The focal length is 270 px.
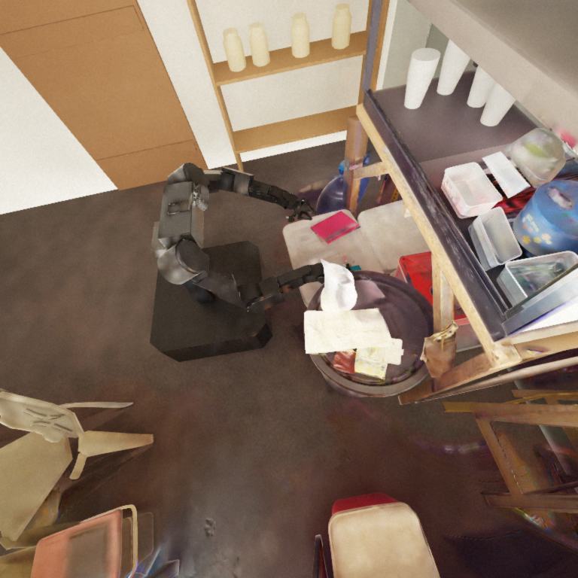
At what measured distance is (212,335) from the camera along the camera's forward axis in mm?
1367

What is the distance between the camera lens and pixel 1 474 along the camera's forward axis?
103.9cm

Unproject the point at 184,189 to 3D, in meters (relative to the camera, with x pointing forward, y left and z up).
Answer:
(1.010, 0.386, 0.370)

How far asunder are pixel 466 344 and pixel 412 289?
0.357 metres

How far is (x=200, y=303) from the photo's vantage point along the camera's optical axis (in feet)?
4.781

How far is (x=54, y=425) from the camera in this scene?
103.2 centimetres

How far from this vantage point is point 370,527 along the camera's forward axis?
86.2 centimetres

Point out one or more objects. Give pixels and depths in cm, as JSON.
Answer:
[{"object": "brown crumpled material", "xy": [430, 351], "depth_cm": 87.0}, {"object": "chair", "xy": [21, 481], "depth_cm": 102.1}, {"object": "flat cream wrinkled sheet", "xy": [333, 339], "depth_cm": 98.1}]

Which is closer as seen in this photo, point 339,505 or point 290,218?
point 339,505

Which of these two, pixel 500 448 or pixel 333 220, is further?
pixel 333 220

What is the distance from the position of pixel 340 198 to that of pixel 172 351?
1.254 m

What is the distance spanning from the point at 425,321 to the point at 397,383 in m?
0.257

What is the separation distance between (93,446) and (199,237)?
0.948m

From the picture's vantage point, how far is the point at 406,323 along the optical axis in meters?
1.008

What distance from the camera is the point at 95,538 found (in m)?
0.962

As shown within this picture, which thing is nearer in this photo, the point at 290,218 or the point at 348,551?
the point at 348,551

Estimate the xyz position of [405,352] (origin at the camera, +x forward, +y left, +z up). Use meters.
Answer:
(0.960, -0.410, -0.224)

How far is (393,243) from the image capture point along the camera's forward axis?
1411 millimetres
